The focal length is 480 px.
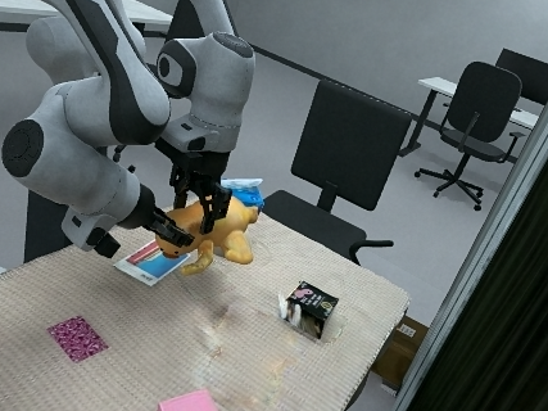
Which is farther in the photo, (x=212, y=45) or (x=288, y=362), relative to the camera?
(x=288, y=362)

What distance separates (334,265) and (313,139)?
848 mm

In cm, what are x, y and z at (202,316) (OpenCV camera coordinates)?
(-13.4, 20.8, 91.4)

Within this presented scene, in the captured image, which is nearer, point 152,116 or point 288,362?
point 152,116

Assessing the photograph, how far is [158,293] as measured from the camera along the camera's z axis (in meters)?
0.94

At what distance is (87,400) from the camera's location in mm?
709

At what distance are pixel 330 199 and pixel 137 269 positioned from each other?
112.1 cm

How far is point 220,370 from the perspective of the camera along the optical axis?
815 millimetres

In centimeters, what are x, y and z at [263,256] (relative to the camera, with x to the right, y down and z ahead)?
(-2.3, 12.0, 114.2)

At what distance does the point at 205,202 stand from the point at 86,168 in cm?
24.7

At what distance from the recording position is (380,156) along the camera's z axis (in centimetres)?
181.8

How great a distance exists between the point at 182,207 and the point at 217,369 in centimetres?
29.9

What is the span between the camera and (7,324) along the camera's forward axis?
0.79 metres

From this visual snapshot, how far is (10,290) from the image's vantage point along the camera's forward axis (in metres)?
0.85

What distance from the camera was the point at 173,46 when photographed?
0.77 m

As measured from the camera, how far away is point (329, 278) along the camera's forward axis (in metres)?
1.14

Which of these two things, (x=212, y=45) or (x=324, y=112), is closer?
(x=212, y=45)
